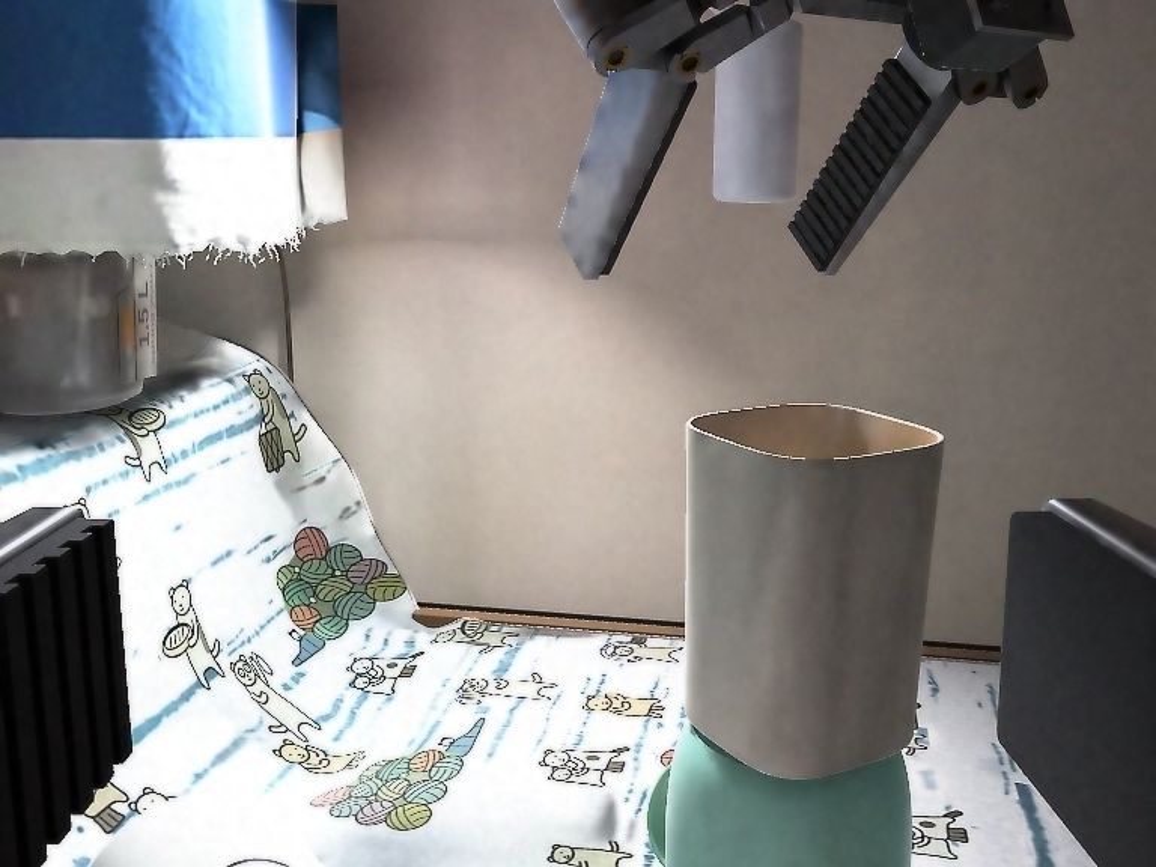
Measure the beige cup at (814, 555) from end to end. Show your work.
Actual size ≈ 12.8 cm
Edge pixels: (812, 778), (816, 403)
Apparent size = √((816 - 812)² + (778 - 403)²) = 375 px
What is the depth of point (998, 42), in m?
0.252
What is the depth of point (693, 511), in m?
0.390
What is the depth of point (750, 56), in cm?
59.9
